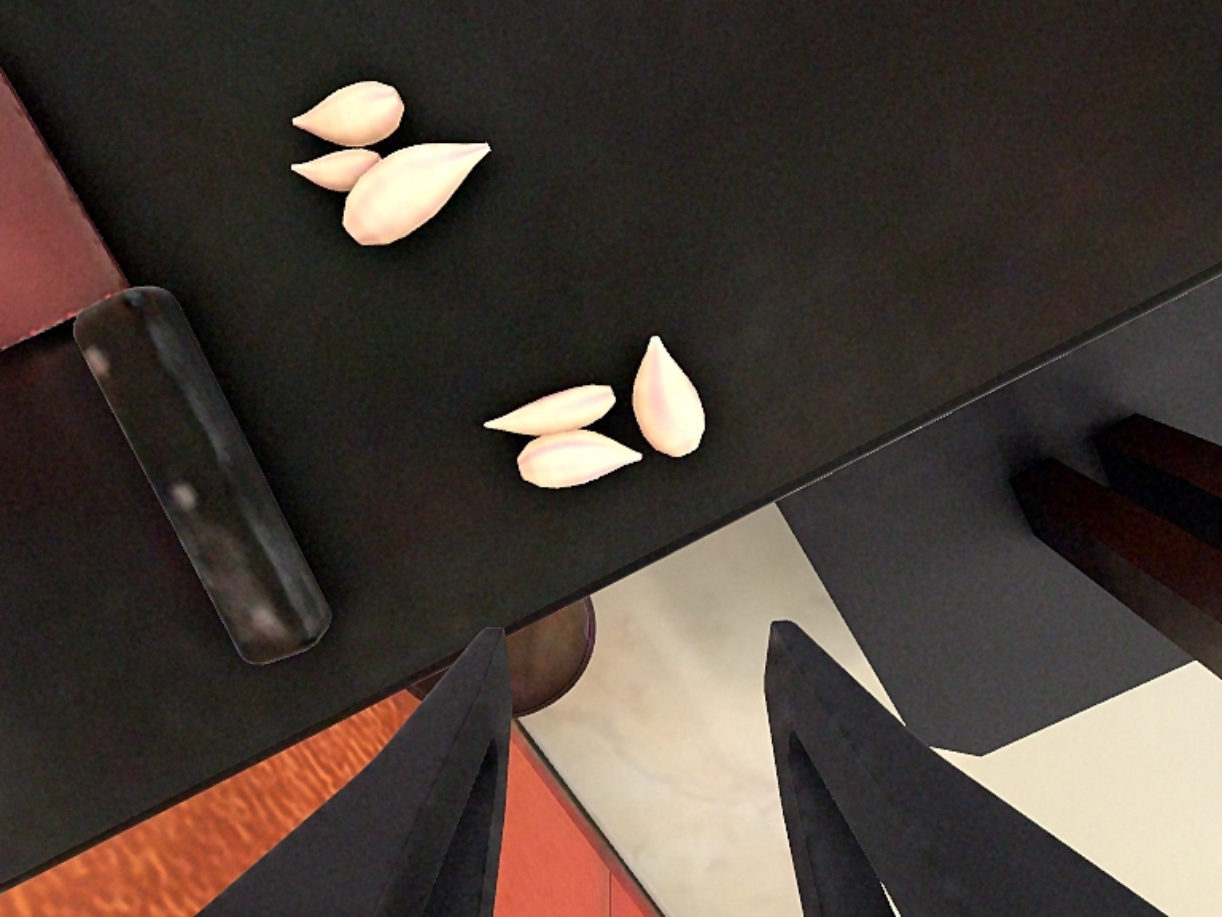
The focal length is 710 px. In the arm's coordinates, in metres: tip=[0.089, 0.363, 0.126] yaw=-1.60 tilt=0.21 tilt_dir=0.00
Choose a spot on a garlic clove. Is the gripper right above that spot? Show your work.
Garlic clove: at (657, 414)
Spot straight below the gripper: (624, 432)
Gap right in the picture ~ 0.010 m
Gap up in the picture ~ 0.009 m
Picture right, in the arm's axes = (cos(yaw), sin(yaw)) = (cos(-1.60), sin(-1.60)) = (-0.029, -1.000)
Picture up, in the arm's axes = (-sin(yaw), cos(yaw)) = (1.000, -0.029)
Move = gap right * picture right + gap up * picture up = 0.010 * (-0.029, -1.000) + 0.009 * (1.000, -0.029) = (0.009, -0.010) m
Goal = tip + move = (0.089, 0.363) + (0.009, -0.010) = (0.098, 0.353) m
Length of the move = sqrt(0.009**2 + (-0.010)**2) = 0.013 m
Lined up (within 0.02 m)? 0.013 < 0.02, so yes
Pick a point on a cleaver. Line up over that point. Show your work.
Cleaver: at (40, 285)
Spot straight below the gripper: (624, 432)
Gap right in the picture ~ -0.155 m
Gap up in the picture ~ 0.047 m
Picture right, in the arm's axes = (cos(yaw), sin(yaw)) = (cos(-1.60), sin(-1.60)) = (-0.029, -1.000)
Picture up, in the arm's axes = (-sin(yaw), cos(yaw)) = (1.000, -0.029)
Move = gap right * picture right + gap up * picture up = -0.155 * (-0.029, -1.000) + 0.047 * (1.000, -0.029) = (0.051, 0.154) m
Goal = tip + move = (0.089, 0.363) + (0.051, 0.154) = (0.140, 0.517) m
Length of the move = sqrt(0.051**2 + 0.154**2) = 0.162 m
Lined up before moving (within 0.02 m)? 0.162 >= 0.02, so no
